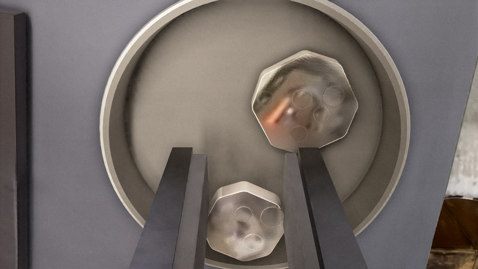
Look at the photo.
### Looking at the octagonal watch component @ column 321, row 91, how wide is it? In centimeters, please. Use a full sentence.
The estimated width of the octagonal watch component @ column 321, row 91 is 2.2 cm.

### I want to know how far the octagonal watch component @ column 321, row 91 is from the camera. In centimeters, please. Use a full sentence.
From where the picture was taken, the octagonal watch component @ column 321, row 91 is about 10.0 cm away.

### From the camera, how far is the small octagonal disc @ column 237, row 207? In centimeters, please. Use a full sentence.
From the viewpoint of this photo, the small octagonal disc @ column 237, row 207 is 9.1 cm away.

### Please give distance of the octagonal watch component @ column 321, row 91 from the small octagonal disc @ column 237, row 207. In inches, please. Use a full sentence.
A straight line from the octagonal watch component @ column 321, row 91 to the small octagonal disc @ column 237, row 207 would be 1.3 in long.

